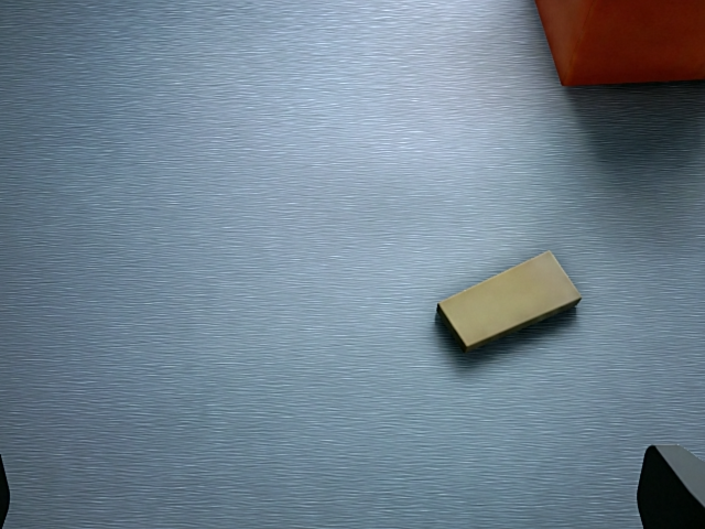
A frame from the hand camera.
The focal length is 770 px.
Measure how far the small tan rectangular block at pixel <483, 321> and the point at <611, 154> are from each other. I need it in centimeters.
13.5
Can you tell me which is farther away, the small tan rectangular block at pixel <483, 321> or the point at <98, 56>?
point at <98, 56>
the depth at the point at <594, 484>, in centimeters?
37.0
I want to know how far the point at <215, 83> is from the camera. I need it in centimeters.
47.0
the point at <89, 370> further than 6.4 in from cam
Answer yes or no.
Yes.
